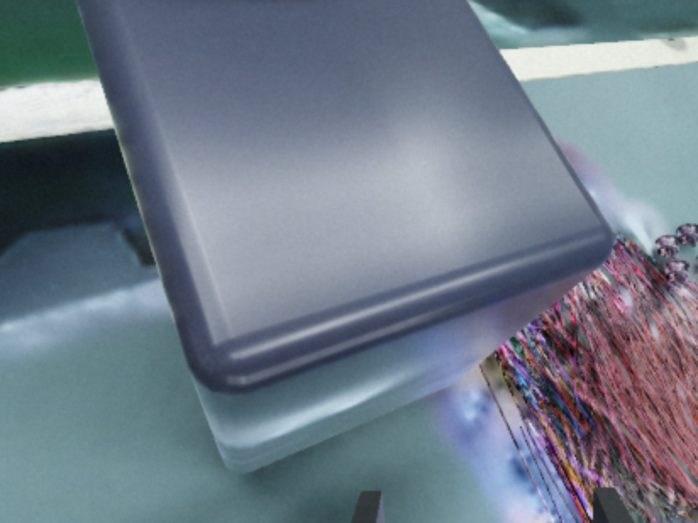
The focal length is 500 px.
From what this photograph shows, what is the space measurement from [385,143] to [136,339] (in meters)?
0.217

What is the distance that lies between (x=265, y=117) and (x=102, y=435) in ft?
0.697

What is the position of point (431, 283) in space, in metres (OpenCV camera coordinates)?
(0.025, 0.007, 0.143)

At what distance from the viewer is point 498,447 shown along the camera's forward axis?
0.311 metres

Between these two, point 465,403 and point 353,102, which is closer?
point 353,102

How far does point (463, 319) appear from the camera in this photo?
0.510 ft

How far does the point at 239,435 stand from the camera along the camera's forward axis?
181 mm

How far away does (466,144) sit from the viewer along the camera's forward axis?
6.77 inches

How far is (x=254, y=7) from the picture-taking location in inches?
7.28

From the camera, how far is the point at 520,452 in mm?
309

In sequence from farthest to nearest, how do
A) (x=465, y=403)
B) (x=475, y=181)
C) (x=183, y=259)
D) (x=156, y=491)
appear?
(x=465, y=403)
(x=156, y=491)
(x=475, y=181)
(x=183, y=259)

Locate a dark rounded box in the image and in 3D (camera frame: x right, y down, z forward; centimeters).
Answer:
[309, 281], at (-0.9, 0.6, 13.7)

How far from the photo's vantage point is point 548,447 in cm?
31.4

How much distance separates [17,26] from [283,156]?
363 millimetres

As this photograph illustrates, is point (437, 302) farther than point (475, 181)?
No

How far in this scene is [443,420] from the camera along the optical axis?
12.42 inches

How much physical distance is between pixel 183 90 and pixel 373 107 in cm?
5.7

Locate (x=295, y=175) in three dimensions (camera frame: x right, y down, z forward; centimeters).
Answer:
(-1.4, -2.5, 15.4)
